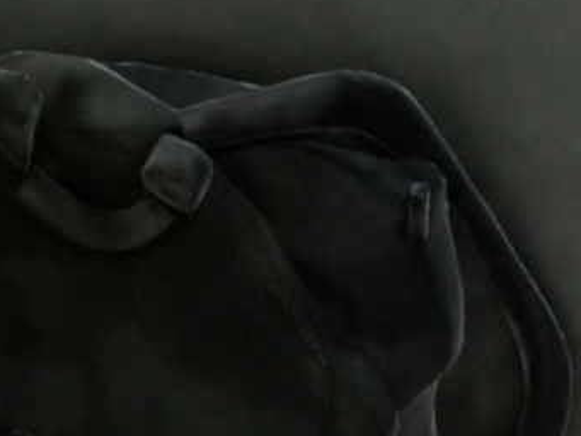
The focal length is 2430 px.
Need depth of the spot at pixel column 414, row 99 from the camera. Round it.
141 centimeters

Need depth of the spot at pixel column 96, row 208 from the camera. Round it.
129 centimeters

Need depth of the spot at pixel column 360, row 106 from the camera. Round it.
131 centimeters

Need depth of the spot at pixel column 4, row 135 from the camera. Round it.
130 centimeters

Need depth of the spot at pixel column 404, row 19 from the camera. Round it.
139 centimeters

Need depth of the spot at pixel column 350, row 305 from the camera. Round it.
133 centimeters

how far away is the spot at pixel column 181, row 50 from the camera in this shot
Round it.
142 centimeters

